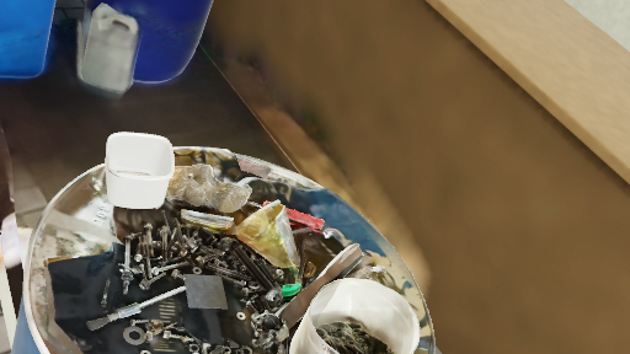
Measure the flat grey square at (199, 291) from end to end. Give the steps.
Physical size ≈ 5.4 cm
Edge pixels: (186, 291), (223, 291)
Size in pixels = 223 - 186 = 37 px
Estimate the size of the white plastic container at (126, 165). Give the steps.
Physical size ≈ 11.6 cm
Edge pixels: (139, 132), (139, 208)
Size in pixels = 208 - 132 = 76 px
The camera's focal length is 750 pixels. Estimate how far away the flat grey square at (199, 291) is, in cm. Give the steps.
Distance from the camera = focal length · physical size / size in pixels = 750 · 5.4 / 37 = 109.5 cm
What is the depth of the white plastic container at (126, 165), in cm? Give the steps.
Distance from the camera = focal length · physical size / size in pixels = 750 · 11.6 / 76 = 114.5 cm
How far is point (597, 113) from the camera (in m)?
1.956
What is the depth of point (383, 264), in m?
1.211
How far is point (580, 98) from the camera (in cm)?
198.8
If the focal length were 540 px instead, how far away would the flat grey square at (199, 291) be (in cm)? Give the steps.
Distance from the camera = focal length · physical size / size in pixels = 540 · 5.4 / 37 = 78.8 cm
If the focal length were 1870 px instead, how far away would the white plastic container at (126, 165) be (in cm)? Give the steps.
Distance from the camera = focal length · physical size / size in pixels = 1870 · 11.6 / 76 = 285.4 cm
